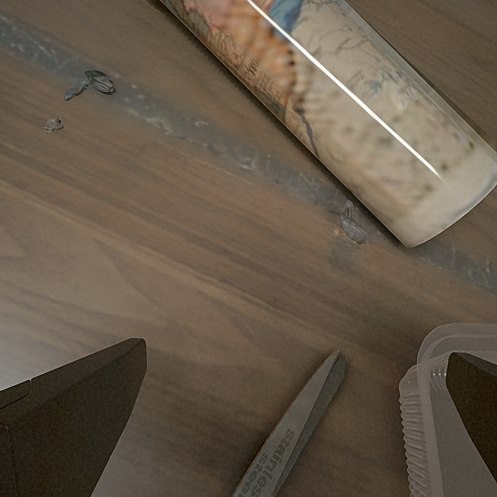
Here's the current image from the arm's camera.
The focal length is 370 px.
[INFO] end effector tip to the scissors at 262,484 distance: 79 mm
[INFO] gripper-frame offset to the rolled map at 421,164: Right: 61 mm, up: 56 mm, forward: 80 mm
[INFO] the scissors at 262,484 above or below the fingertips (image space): Below
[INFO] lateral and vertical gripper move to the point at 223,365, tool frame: Left: 28 mm, down: 36 mm
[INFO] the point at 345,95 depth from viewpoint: 174 mm
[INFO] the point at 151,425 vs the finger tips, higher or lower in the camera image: Lower
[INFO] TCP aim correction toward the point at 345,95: Right: 27 mm, up: 87 mm
